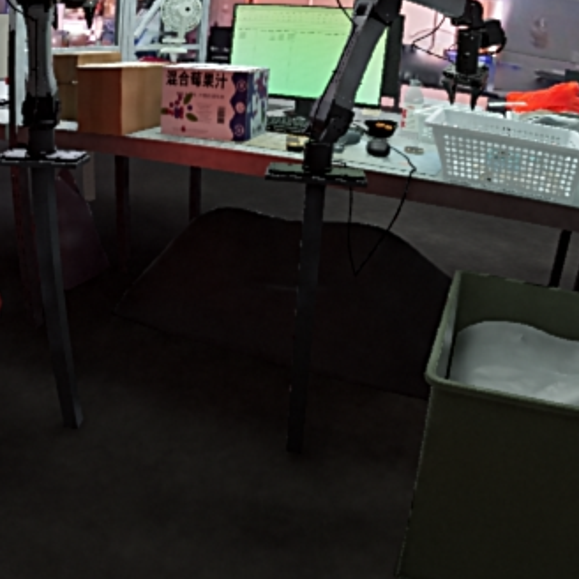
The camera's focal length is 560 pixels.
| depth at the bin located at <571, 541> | 87.5 cm |
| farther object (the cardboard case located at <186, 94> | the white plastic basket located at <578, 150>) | the cardboard case |
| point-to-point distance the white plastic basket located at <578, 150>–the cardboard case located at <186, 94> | 99.2 cm |
